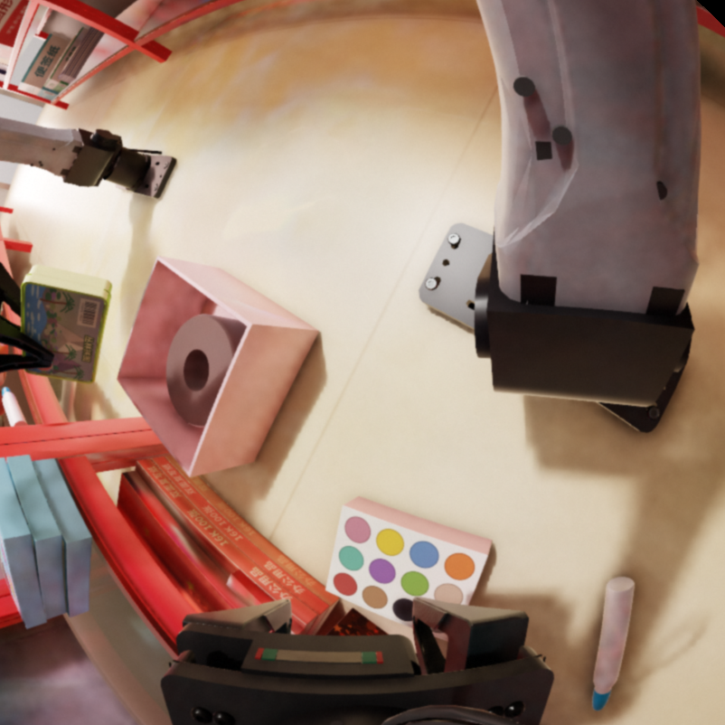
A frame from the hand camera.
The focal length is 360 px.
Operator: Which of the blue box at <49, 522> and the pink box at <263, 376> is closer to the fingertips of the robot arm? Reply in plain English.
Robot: The nearer one: the pink box.
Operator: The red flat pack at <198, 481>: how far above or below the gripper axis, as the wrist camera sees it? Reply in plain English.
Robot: Looks like 3.1 centimeters up.
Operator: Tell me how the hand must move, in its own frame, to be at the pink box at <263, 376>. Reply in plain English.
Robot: The TCP reaches the pink box at <263, 376> after a tool-frame translation of 7.0 centimeters to the left, 13.6 centimeters up and 11.7 centimeters forward.
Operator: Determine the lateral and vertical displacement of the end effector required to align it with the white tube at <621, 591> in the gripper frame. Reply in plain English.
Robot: Move the gripper 19.2 centimeters to the right and 2.8 centimeters down.
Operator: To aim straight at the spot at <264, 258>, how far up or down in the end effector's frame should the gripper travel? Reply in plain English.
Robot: That's 26.5 centimeters up, gripper frame.
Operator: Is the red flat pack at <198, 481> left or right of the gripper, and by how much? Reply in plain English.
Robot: Looks like 17.5 centimeters to the left.
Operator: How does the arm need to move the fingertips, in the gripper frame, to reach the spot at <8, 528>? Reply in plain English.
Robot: It needs 25.8 centimeters to the left, 1.2 centimeters up and 1.5 centimeters forward.
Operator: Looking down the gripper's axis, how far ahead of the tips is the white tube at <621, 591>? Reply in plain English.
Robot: That'd be 2.2 centimeters.
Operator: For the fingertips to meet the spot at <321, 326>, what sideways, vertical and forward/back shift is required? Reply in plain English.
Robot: 2.5 centimeters to the left, 18.4 centimeters up and 14.0 centimeters forward in the hand's frame.
